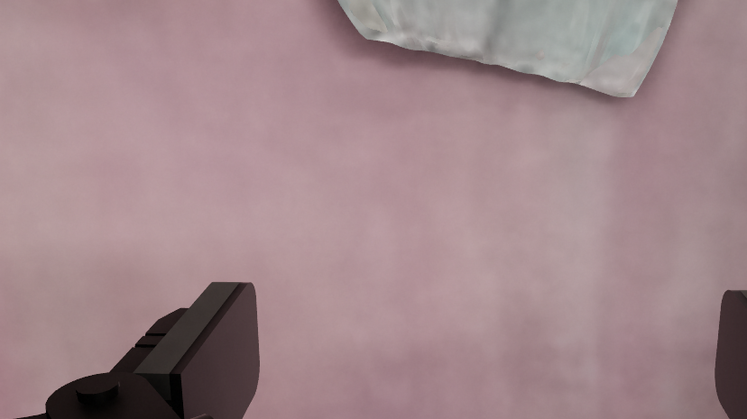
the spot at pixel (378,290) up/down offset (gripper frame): Down 3.2 centimetres.
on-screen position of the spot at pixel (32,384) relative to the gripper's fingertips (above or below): Below.
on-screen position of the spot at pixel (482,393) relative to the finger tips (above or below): Below.
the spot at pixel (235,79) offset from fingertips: Left 7.2 centimetres / up 3.6 centimetres / forward 8.9 centimetres.
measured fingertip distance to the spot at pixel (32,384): 18.3 centimetres.
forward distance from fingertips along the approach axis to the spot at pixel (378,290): 9.2 centimetres.
